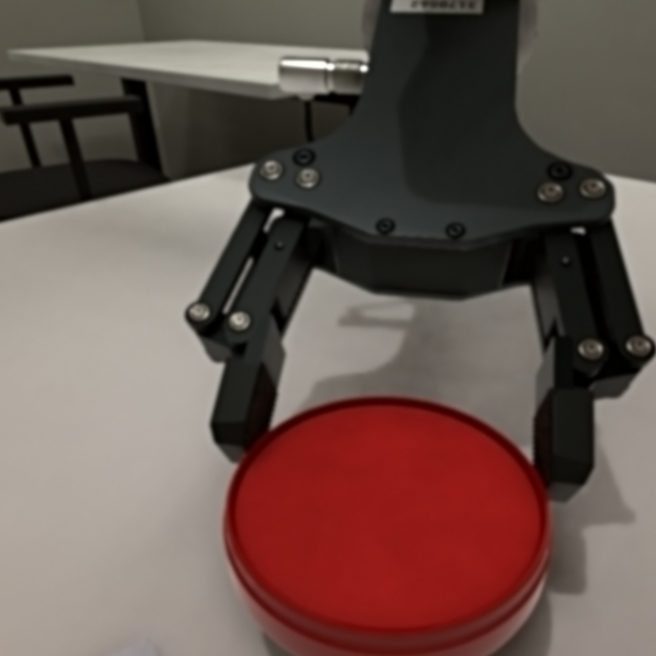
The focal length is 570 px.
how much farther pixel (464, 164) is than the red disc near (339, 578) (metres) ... 0.053
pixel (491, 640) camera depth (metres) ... 0.088
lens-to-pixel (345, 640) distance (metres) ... 0.085
